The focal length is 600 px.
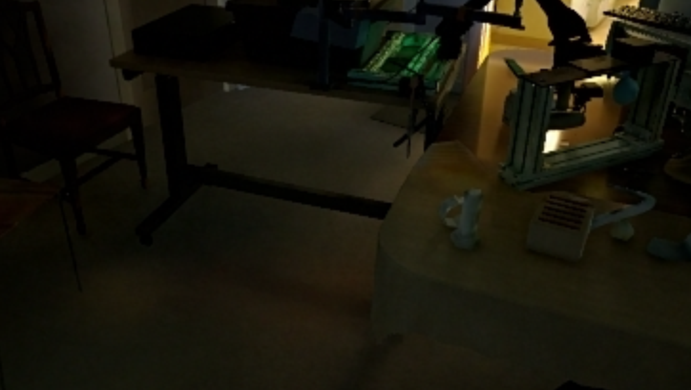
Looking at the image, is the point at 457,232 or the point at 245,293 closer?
the point at 457,232

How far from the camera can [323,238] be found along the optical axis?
260.6 cm

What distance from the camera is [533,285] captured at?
1.178 m

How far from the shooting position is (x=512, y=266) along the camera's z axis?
122.7 centimetres

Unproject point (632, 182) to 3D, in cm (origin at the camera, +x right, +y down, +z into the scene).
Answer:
(68.4, -3.4, 152.1)

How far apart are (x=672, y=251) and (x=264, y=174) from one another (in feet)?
6.901

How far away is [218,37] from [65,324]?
115.9 centimetres

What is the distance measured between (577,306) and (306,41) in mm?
1214

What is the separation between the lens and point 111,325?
2.107m

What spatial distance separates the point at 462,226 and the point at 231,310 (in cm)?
119.9

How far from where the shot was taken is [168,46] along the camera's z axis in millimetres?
2056

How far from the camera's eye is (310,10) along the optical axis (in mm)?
1859

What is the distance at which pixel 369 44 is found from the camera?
2009 mm

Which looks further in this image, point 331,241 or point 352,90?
point 331,241

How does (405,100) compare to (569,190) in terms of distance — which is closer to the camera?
(569,190)

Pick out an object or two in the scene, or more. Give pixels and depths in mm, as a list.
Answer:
- black box (174,35): 2029 mm
- slotted block (565,238): 1224 mm
- wooden chair (62,121): 2517 mm

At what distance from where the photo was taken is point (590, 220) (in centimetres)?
127.2

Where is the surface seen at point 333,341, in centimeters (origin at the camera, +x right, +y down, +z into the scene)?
(-4.8, 49.2, 209.4)
